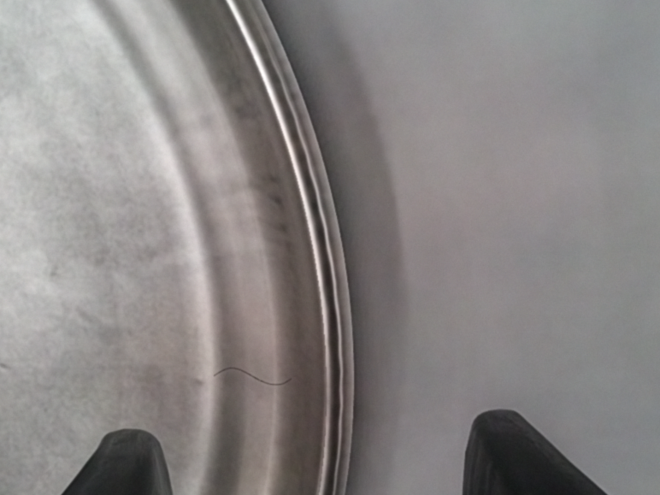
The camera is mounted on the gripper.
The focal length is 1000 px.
> What's the distance to the spot at x=433, y=486 from the camera position?
Options: 17.7cm | 33.6cm | 9.3cm
17.7cm
> Please report the distance between the lens and the spot at x=445, y=179.
Options: 11.6cm | 16.6cm
16.6cm
> Guess how far the spot at x=233, y=437 is from the lens.
Options: 34.4cm | 67.8cm | 8.8cm | 17.4cm
17.4cm
> In the actual world, the spot at x=433, y=486 is how far from the spot at x=267, y=23?
Options: 8.6cm | 2.4cm | 4.6cm
8.6cm
